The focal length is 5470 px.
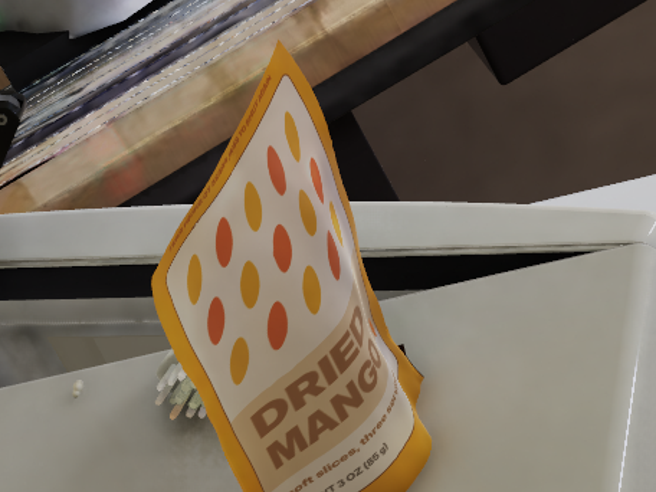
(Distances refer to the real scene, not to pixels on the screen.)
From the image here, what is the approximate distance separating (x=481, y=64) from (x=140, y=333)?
71.91 inches

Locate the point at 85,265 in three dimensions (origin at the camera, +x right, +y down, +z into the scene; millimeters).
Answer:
(-114, 9, 2582)

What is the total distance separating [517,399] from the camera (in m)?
2.369

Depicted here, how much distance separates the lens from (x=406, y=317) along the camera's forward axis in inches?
96.25

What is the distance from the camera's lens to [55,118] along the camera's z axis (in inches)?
125.71

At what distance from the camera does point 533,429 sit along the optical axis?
2349 mm

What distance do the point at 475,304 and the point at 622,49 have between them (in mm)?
1950

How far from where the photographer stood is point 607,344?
2.372 m

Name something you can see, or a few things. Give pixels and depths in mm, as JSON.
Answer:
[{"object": "food pouch", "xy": [292, 324], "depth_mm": 2293}]

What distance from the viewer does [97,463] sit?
2455mm

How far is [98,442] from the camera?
2467mm

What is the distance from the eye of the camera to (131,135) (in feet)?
10.470

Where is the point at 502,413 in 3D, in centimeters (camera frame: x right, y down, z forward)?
(7.6, 7.2, 236.6)

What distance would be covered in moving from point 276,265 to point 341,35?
0.919 meters
